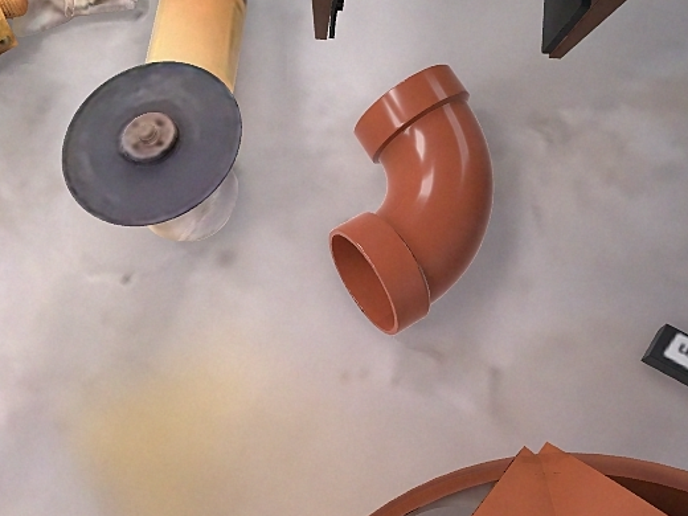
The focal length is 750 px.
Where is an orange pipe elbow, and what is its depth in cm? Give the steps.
Location: (449, 158)
Endpoints: (384, 333), (447, 65)
Apparent span = sqrt((447 - 384)^2 + (333 - 65)^2) = 275 px
Actual span ≈ 15.8 cm
Depth = focal length * actual span / apparent span = 750 * 15.8 / 275 = 43.1 cm
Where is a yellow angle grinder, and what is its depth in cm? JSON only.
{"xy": [140, 118], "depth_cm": 41.7}
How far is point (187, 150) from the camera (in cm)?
41.0
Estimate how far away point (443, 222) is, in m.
0.405
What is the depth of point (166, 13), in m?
0.484
